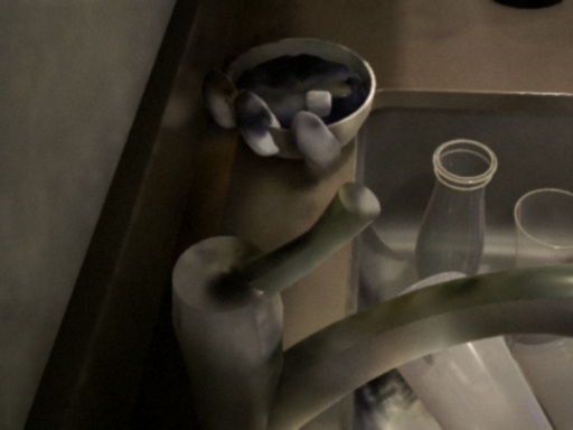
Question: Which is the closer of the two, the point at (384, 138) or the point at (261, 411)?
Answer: point at (261, 411)

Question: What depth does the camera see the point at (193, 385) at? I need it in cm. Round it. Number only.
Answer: 40

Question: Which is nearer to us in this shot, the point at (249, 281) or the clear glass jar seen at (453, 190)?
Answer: point at (249, 281)

